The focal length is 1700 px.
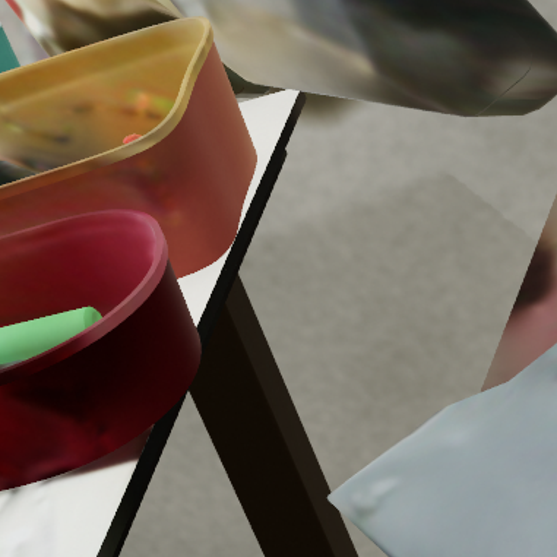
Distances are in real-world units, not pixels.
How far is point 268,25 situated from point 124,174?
0.165 m

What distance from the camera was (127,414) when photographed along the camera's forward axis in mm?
656

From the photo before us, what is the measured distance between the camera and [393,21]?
2.712 feet

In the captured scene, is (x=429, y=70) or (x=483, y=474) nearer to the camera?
(x=483, y=474)

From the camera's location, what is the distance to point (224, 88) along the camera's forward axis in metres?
0.815

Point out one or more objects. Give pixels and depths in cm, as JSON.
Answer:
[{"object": "yellow rectangular tub", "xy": [69, 122], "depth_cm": 87.4}]

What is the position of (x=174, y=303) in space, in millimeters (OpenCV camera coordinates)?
(-41, 10, 677)

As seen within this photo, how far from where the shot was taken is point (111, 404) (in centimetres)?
65.1

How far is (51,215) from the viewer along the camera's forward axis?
73.9 cm

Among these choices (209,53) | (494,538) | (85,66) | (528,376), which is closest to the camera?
(494,538)

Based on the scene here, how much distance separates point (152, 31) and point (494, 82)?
0.563 feet

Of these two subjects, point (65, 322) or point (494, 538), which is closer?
point (494, 538)

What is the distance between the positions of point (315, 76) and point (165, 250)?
0.219 meters

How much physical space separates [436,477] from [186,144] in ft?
0.678

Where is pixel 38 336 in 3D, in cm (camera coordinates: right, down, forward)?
(-10.3, 2.5, 73.1)

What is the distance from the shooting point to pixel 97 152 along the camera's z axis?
882mm

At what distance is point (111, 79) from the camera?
2.824 ft

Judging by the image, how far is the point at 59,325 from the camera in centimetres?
72.9
